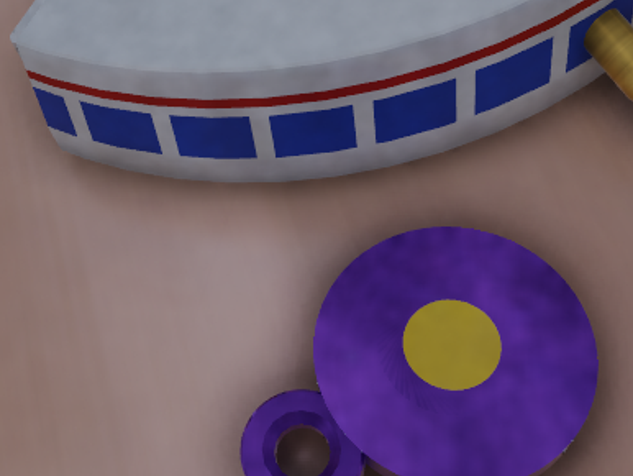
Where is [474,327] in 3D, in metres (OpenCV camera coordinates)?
(0.021, 0.012, 0.128)

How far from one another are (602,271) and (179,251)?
0.065 meters

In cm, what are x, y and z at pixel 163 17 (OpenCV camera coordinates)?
(-2.3, -3.4, 13.4)

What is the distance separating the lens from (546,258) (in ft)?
0.471

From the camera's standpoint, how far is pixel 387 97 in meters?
0.137

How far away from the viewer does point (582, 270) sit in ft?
0.467

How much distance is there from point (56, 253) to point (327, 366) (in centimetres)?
5.3

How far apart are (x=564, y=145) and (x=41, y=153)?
0.296 ft

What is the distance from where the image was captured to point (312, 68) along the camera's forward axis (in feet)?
0.424

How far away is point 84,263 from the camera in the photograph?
149mm

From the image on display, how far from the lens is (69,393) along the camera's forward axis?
139mm

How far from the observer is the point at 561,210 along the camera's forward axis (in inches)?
5.78

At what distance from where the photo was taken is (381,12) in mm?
131
